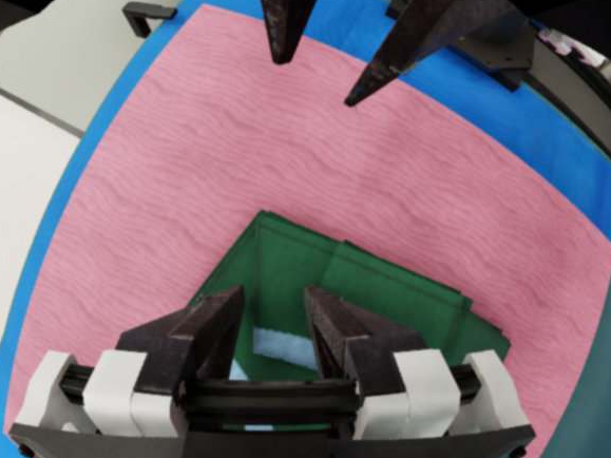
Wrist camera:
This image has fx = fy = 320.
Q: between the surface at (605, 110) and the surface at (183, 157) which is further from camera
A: surface at (605, 110)
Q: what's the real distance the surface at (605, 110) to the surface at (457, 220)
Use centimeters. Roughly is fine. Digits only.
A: 53
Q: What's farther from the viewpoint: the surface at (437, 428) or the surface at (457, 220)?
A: surface at (457, 220)
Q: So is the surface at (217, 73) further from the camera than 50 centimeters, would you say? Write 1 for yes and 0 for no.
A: 0
